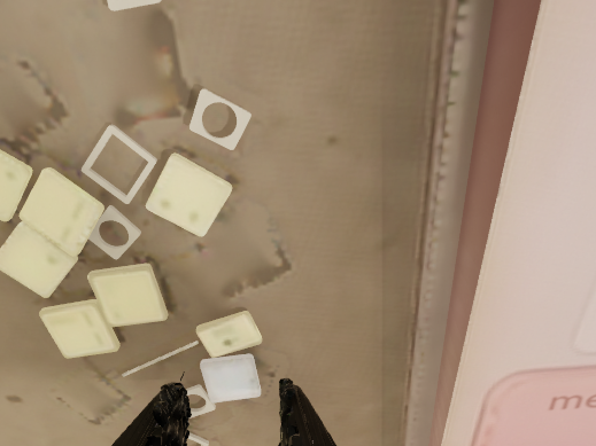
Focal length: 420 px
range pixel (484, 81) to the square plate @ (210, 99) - 0.051 m.
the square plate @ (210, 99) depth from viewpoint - 0.079 m.
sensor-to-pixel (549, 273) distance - 0.082 m.
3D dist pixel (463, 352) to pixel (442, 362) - 0.023 m.
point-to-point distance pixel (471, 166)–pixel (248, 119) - 0.046 m.
